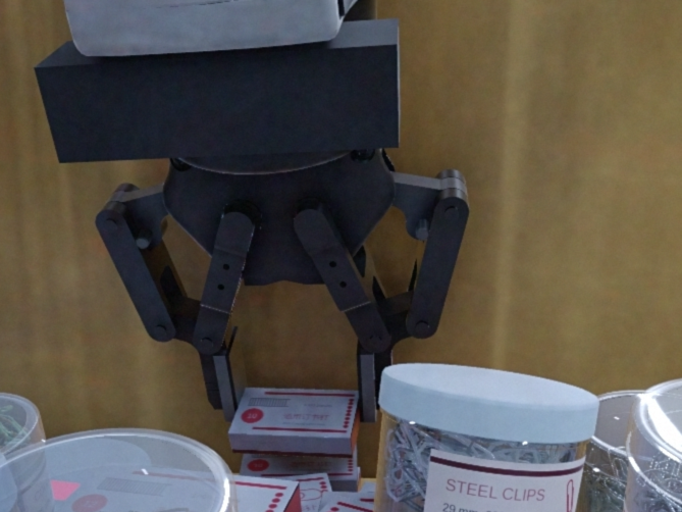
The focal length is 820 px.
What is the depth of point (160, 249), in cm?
32.7
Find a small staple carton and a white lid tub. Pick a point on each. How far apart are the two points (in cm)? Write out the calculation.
Small staple carton: pixel (321, 421), depth ≈ 33.5 cm
White lid tub: pixel (516, 496), depth ≈ 21.1 cm
Offset across the image ≈ 4.7 cm
Depth offset = 33.5 - 21.1 = 12.4 cm
Distance = sqrt(offset across the image^2 + depth offset^2) = sqrt(4.7^2 + 12.4^2) = 13.3 cm
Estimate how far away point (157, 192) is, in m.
0.302
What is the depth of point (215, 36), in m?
0.186
